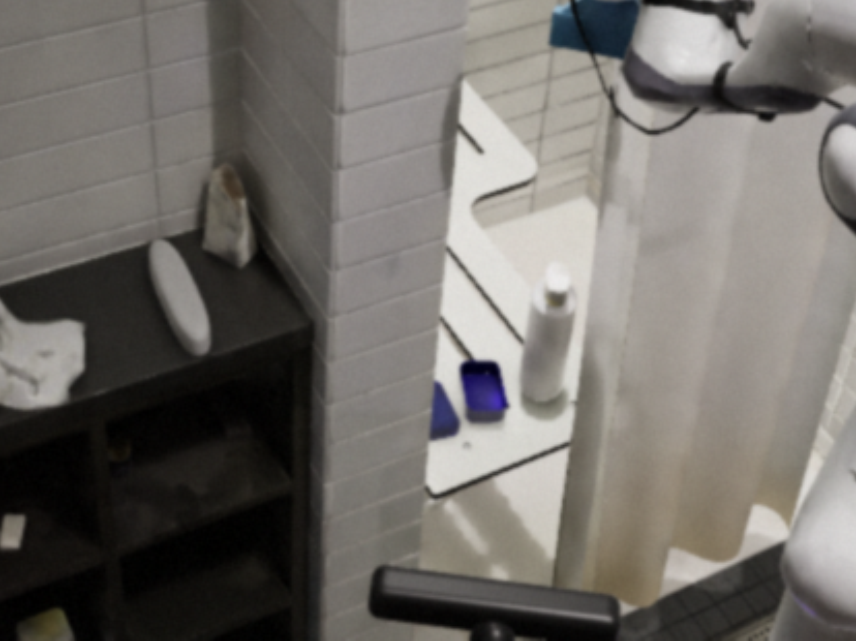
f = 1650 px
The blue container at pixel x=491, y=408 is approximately 0.07 meters in width.
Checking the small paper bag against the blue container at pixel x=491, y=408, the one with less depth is the small paper bag.
